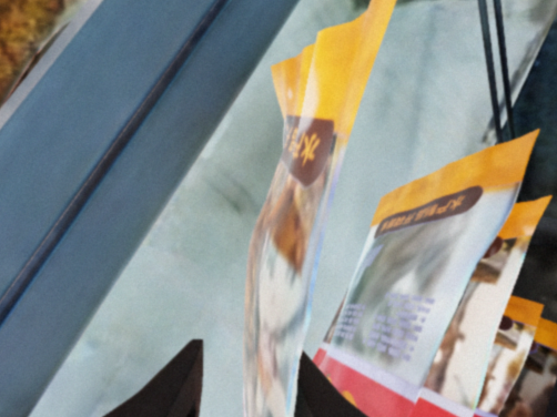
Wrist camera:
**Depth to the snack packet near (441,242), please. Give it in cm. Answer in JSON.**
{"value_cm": 17.3}

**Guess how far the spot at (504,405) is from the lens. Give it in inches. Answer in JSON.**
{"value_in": 13.6}

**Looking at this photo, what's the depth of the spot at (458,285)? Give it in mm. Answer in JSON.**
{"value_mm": 148}

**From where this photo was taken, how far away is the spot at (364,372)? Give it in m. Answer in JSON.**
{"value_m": 0.168}

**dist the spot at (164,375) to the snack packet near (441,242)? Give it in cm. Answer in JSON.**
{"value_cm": 12.8}

